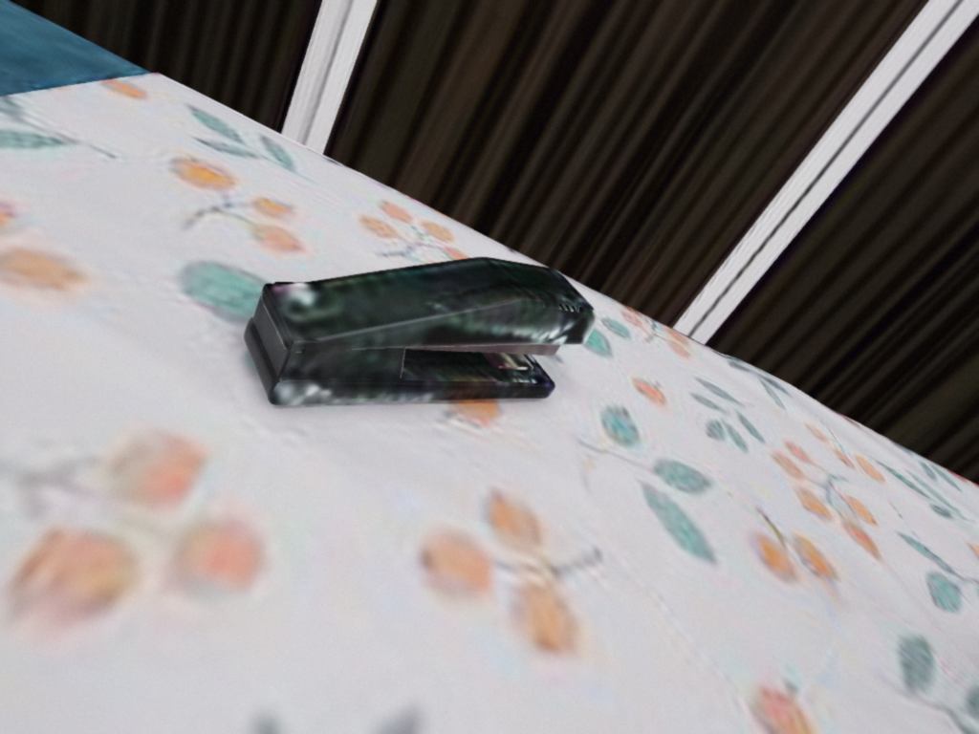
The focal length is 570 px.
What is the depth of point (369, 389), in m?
0.18
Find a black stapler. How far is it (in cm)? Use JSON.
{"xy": [396, 344], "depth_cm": 17.3}
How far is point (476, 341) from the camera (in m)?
0.19
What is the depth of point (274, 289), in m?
0.17
